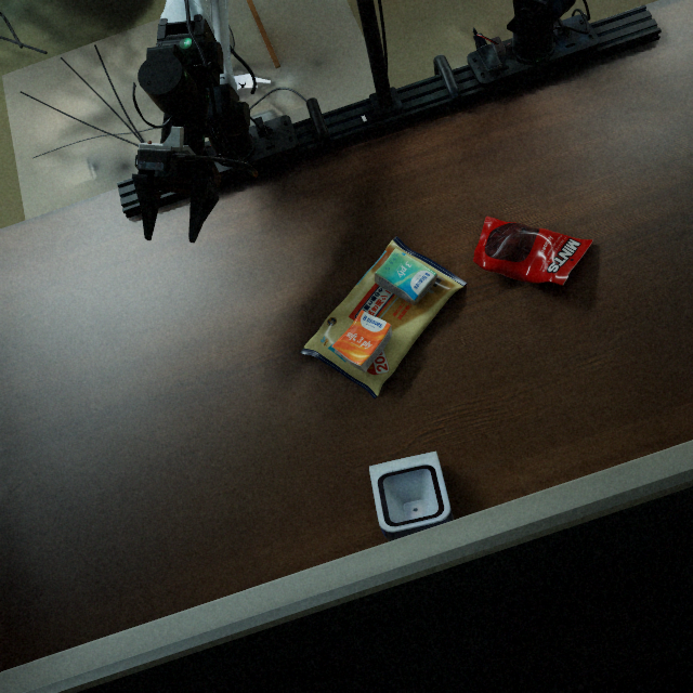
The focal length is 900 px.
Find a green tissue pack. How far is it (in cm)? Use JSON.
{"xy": [400, 279], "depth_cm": 125.2}
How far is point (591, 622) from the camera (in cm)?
72.4
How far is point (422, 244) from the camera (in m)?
1.337
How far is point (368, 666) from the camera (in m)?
0.737
